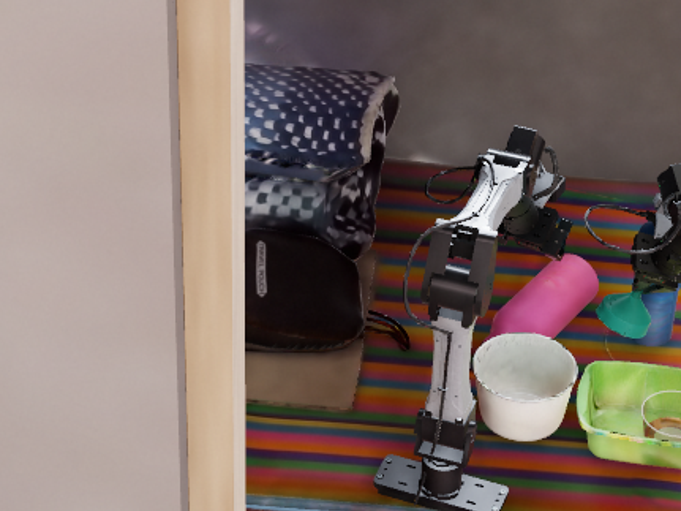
Query: Does the beige sheet @ column 263, row 378 appear deeper in the image than point column 226, row 459? (yes/no)
Result: yes
Query: How far does the camera sit from the round white container @ column 511, row 363?
Result: 351 cm
Query: Find which of point column 261, row 162 and point column 206, row 290 lies farther from the camera.
Result: point column 261, row 162
Query: I'm wondering how far point column 226, row 459 is from the round white container @ column 511, row 363.
Result: 147 cm
Query: which one closer to camera, point column 89, row 116 or point column 427, row 209?
Result: point column 89, row 116
